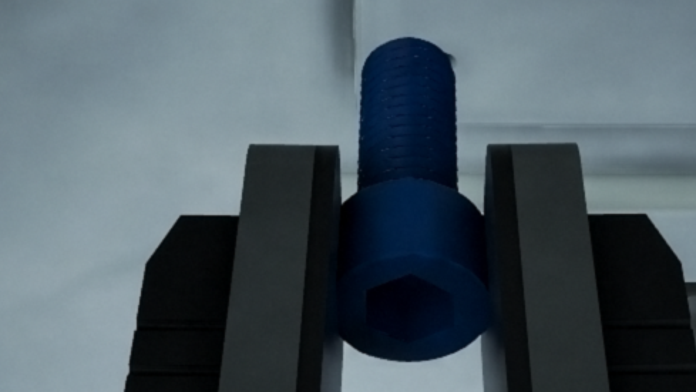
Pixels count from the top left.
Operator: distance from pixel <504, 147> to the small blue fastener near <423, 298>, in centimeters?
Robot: The direct distance between pixel <504, 147> and the small blue fastener near <423, 298> works out to 1.6 cm.
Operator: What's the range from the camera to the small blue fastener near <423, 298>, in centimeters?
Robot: Looking through the camera, the small blue fastener near <423, 298> is about 13.6 cm away.
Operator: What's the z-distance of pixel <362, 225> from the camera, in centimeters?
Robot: Measured from the camera, pixel <362, 225> is 12.9 cm away.
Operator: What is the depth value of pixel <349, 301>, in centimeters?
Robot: Pixel <349, 301> has a depth from the camera of 13.0 cm.
